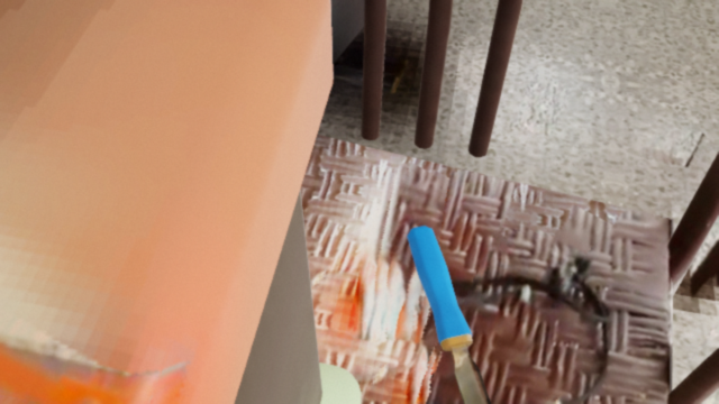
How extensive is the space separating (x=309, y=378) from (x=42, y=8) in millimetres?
224

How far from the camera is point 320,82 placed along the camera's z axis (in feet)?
0.608

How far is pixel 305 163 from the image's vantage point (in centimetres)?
18.2

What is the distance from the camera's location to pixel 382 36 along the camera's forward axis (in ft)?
1.680

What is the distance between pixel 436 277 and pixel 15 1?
36.2 centimetres

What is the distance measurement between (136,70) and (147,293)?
57 millimetres

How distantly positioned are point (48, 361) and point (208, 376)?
2.9 cm

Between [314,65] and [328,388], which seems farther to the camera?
[328,388]

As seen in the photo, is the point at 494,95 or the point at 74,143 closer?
the point at 74,143

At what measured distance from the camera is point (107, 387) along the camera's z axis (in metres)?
0.105

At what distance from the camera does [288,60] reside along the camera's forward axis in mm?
156

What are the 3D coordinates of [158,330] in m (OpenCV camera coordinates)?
(-0.035, 0.022, 0.112)

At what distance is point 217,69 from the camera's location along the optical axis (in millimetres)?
146

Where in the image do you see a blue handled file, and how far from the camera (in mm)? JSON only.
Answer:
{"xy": [419, 241], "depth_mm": 492}

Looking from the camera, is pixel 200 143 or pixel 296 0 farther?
pixel 296 0

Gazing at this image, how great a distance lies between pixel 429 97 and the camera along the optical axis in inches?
21.40

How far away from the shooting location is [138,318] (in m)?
0.112

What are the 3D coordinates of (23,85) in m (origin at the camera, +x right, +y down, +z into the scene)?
(-0.074, -0.026, 0.143)
